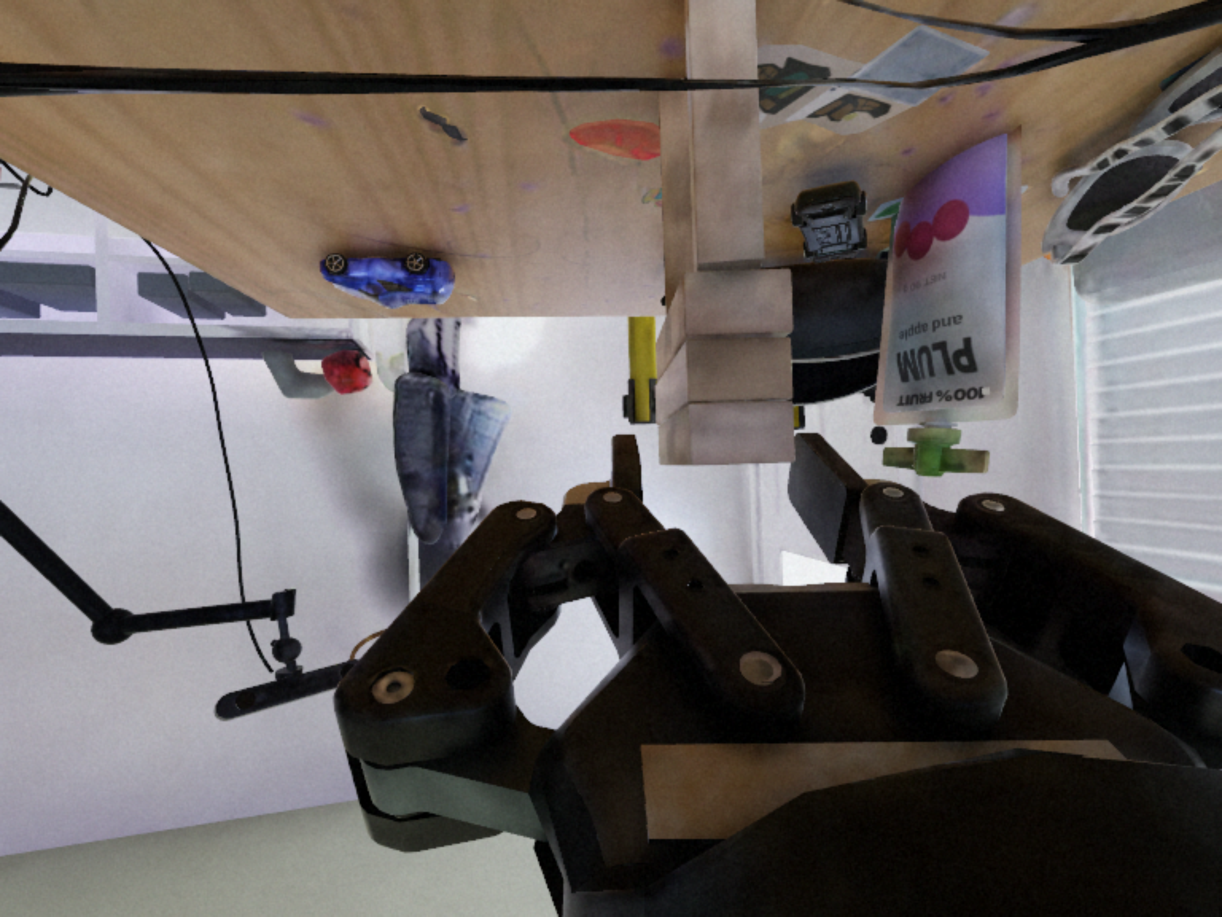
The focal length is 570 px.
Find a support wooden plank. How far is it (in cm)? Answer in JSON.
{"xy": [734, 175], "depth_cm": 12.4}
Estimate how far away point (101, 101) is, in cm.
17.9
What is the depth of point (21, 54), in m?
0.158
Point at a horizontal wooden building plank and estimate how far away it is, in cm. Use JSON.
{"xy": [731, 314], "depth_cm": 12.8}
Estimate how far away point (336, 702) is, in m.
0.075
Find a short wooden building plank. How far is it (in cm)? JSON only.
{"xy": [686, 378], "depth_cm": 13.3}
